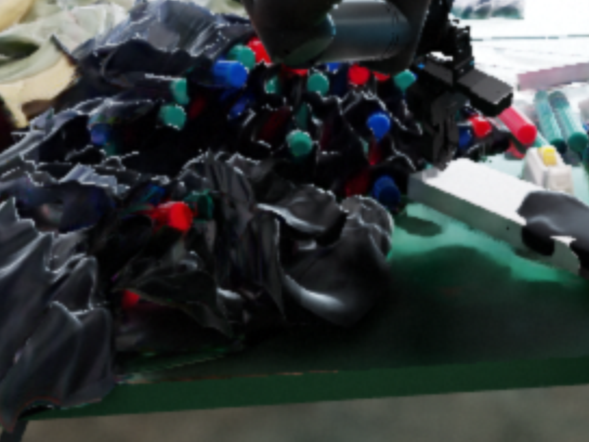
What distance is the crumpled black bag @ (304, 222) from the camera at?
~1.071 m
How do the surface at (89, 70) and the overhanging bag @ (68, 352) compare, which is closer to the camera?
The overhanging bag @ (68, 352)
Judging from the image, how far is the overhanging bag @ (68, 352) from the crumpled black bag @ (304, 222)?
~0.334 m
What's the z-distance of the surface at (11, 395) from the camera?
~0.841 m
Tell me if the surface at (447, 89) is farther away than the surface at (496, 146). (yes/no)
No
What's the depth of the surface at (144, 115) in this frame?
~1.274 m
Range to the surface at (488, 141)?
~1.487 m
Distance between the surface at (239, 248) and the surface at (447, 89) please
~0.367 m
